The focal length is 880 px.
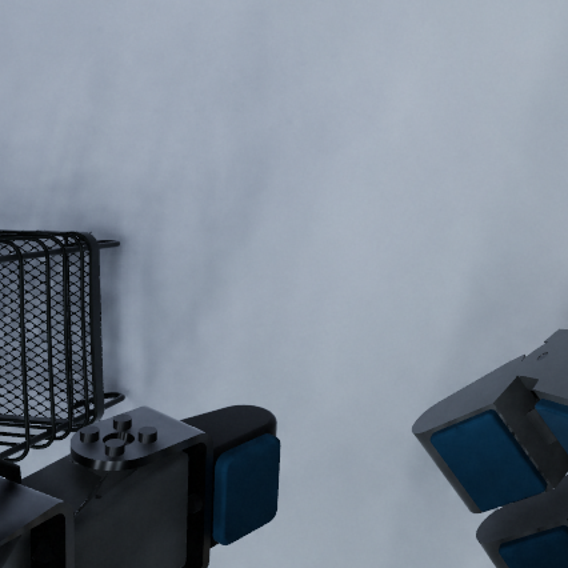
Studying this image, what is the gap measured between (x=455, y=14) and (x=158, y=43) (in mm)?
124

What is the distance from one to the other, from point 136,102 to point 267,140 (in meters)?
0.06

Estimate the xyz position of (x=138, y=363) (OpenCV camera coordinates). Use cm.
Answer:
(-6.3, 3.4, 38.6)

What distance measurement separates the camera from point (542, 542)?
196 mm

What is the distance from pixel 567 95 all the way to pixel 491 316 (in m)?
0.09

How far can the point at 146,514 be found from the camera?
17.7 cm

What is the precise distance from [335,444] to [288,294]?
0.07 m

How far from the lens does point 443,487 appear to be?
13.77 inches

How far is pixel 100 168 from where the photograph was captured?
15.01 inches

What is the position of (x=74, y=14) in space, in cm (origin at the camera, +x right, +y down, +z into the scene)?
(-8.9, -11.5, 37.7)

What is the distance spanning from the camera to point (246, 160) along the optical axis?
1.181 ft

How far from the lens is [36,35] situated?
38.4 centimetres

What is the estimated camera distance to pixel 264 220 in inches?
14.19

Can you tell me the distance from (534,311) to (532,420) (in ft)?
0.47

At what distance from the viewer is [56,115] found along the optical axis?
1.263 feet

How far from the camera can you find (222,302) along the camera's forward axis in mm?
371

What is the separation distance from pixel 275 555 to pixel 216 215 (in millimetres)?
145

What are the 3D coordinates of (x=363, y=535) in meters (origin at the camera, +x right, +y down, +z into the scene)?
(0.033, 0.103, 0.363)
